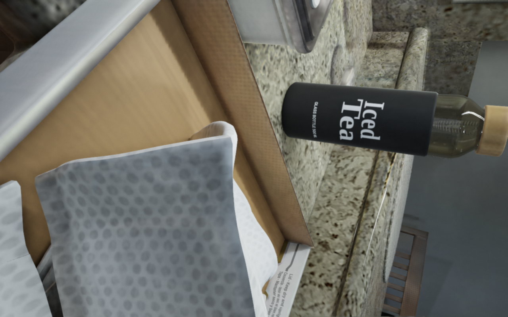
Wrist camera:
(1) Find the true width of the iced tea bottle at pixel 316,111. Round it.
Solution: ~3in
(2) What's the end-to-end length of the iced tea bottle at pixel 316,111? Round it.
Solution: ~8in
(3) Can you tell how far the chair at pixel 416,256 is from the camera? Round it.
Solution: ~58in
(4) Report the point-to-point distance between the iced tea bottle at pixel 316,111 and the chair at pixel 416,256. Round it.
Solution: ~52in
